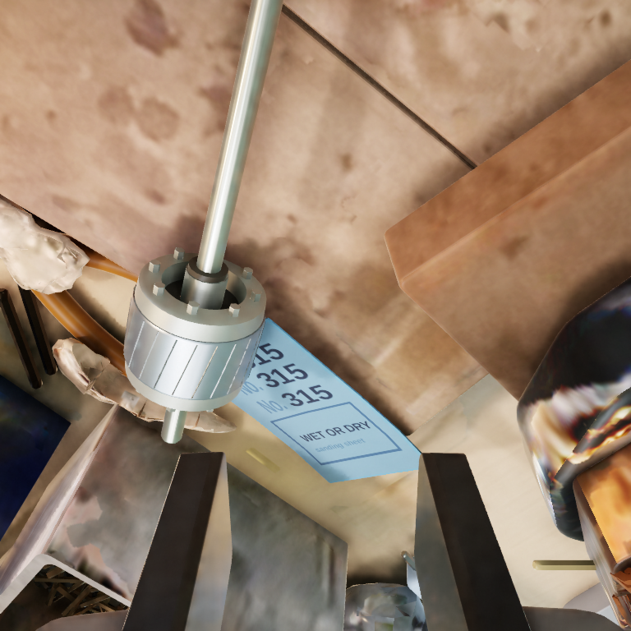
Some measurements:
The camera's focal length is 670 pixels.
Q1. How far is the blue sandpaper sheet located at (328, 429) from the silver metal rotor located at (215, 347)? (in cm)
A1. 9.7 cm or so.

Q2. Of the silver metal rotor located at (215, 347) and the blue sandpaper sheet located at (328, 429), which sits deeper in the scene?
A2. It's the blue sandpaper sheet.

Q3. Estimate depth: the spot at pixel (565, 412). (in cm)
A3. Approximately 18.1 cm.

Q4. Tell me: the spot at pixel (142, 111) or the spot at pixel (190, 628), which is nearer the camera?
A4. The spot at pixel (190, 628) is the nearer one.

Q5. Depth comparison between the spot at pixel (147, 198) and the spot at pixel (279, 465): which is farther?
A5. That would be the spot at pixel (279, 465).

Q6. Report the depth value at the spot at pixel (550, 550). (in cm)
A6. Looks like 34.0 cm.

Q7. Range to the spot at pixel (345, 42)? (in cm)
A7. Maybe 19.6 cm.

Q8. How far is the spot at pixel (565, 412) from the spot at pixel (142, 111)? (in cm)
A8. ~15.7 cm

